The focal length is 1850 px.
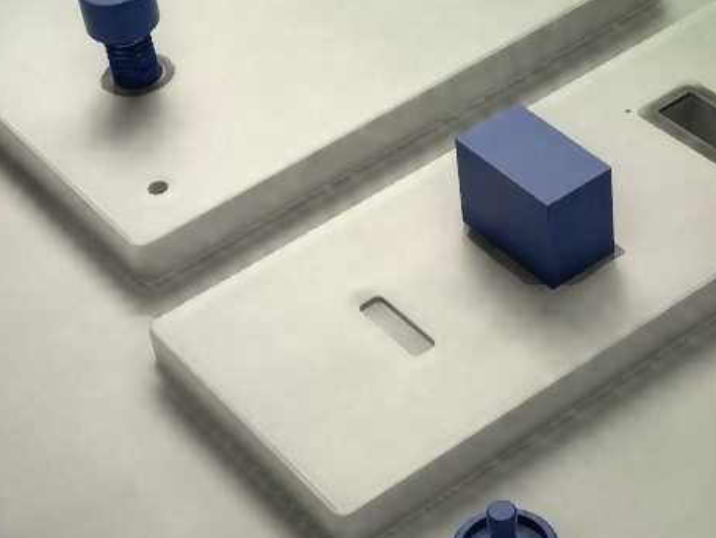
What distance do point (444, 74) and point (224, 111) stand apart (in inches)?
1.48

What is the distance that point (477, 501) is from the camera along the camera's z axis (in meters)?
0.254

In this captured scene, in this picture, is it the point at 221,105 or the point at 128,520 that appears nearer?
the point at 128,520

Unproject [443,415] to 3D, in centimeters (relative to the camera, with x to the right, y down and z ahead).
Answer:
(1.2, 2.0, 25.5)

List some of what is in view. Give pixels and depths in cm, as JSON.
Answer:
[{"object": "blue rectangular block", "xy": [563, 216], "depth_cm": 26.3}]

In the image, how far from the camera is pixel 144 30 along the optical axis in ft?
1.016

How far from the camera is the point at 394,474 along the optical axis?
24.8cm

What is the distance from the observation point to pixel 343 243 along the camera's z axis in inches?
11.15

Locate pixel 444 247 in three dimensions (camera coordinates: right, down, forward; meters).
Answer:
(0.013, -0.003, 0.280)

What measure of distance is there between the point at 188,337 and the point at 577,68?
0.093 metres

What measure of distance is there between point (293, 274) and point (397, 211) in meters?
0.020

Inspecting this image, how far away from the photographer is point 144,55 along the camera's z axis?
31.6 centimetres

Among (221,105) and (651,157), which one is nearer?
(651,157)

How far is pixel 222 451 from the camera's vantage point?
266 mm

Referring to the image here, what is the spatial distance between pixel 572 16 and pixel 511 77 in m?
0.015

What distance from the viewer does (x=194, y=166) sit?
30.1cm

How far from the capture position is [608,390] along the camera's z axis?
265mm

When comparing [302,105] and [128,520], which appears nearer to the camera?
[128,520]
